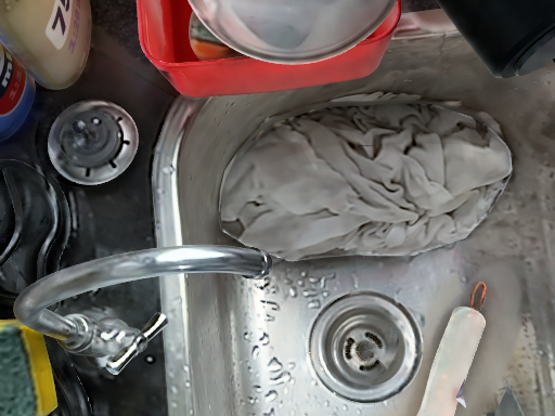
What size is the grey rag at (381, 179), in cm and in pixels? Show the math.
Physical span ≈ 25.3 cm
Endpoints: (223, 187), (511, 174)
Span in the image = √((511 - 223)² + (187 - 174)²) = 288 px
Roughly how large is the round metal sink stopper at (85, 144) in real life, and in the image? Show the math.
Physical span ≈ 6.9 cm
Endpoints: (52, 162), (133, 121)
Span in the image = √((133 - 52)² + (162 - 121)²) = 91 px
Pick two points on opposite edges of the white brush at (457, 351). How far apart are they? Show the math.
Physical span ≈ 3.1 cm
Endpoints: (439, 345), (473, 357)
Span in the image = √((473 - 439)² + (357 - 345)²) = 36 px
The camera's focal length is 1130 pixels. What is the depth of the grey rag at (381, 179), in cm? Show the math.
Depth = focal length · physical span / span in the image = 1130 · 25.3 / 288 = 99.3 cm
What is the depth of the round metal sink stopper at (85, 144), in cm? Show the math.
Depth = focal length · physical span / span in the image = 1130 · 6.9 / 91 = 85.7 cm
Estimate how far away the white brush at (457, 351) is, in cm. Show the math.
Depth = focal length · physical span / span in the image = 1130 · 3.1 / 36 = 97.3 cm
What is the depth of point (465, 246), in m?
1.016
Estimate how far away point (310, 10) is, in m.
0.713
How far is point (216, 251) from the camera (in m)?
0.629
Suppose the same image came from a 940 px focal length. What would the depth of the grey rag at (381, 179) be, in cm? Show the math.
Depth = focal length · physical span / span in the image = 940 · 25.3 / 288 = 82.6 cm
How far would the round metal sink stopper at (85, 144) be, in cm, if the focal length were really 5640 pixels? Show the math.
Depth = focal length · physical span / span in the image = 5640 · 6.9 / 91 = 427.6 cm
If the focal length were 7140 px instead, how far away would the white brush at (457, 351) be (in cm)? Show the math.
Depth = focal length · physical span / span in the image = 7140 · 3.1 / 36 = 614.8 cm
